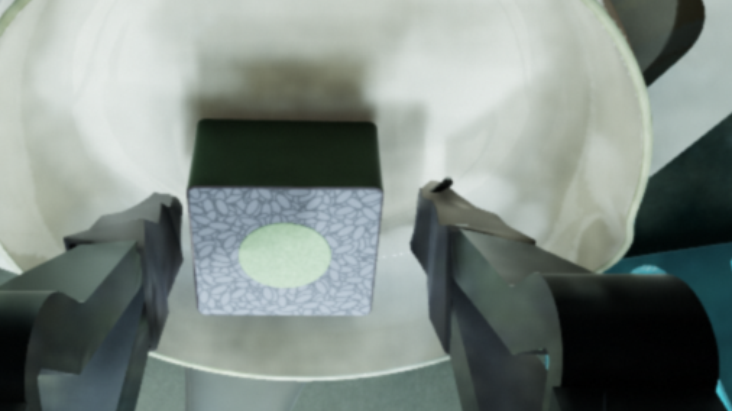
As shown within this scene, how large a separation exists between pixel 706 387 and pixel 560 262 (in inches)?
1.32

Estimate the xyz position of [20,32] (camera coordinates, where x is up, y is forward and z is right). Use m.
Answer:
(0.030, 0.148, -0.060)

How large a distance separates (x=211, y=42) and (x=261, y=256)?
0.04 meters

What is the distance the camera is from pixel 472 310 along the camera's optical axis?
15.8cm

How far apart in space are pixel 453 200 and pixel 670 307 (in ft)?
0.21

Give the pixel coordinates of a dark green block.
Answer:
(285, 210)

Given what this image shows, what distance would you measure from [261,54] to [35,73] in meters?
0.04

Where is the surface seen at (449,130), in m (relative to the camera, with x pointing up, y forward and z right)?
(0.015, 0.182, 0.017)

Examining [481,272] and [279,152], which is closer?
[481,272]

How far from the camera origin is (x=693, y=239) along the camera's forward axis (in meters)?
0.27

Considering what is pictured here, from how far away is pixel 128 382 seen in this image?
148mm

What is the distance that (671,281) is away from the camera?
11.3cm

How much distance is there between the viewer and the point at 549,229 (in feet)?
0.61

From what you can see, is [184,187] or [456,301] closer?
[456,301]

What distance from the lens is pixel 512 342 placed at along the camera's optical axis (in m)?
0.13

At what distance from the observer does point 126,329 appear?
0.15 m

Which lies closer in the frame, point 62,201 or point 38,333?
point 38,333

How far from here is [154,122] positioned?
176 mm
